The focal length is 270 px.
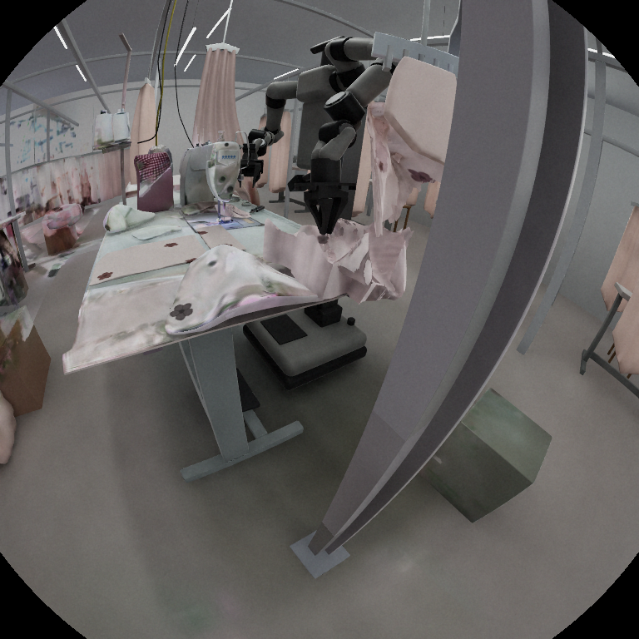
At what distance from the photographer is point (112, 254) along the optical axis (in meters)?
0.446

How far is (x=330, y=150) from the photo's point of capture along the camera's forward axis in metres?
0.412

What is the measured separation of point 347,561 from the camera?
61.9 centimetres

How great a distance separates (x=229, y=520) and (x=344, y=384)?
81.1 cm

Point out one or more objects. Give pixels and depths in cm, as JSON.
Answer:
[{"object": "grey metal post", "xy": [527, 148], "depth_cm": 8.4}, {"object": "pink flower print fabric", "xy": [126, 265], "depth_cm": 40.3}, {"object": "white sewing machine", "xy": [209, 161], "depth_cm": 53.2}]

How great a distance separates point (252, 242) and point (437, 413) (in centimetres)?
47.9

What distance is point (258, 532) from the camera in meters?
0.677

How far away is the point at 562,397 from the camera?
128.2 centimetres

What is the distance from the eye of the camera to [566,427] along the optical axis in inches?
42.12

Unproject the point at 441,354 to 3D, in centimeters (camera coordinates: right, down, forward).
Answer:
(7.5, 2.1, 15.5)

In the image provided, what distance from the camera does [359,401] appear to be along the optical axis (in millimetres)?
1214

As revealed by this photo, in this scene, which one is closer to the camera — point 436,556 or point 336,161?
point 336,161

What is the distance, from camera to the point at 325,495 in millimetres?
821

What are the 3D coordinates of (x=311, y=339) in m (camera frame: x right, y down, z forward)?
(-0.036, 0.093, 1.240)

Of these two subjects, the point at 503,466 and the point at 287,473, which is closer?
the point at 503,466

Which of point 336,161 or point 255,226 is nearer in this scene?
point 336,161

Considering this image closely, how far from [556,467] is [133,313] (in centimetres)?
172.4

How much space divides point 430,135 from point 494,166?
1.292 ft
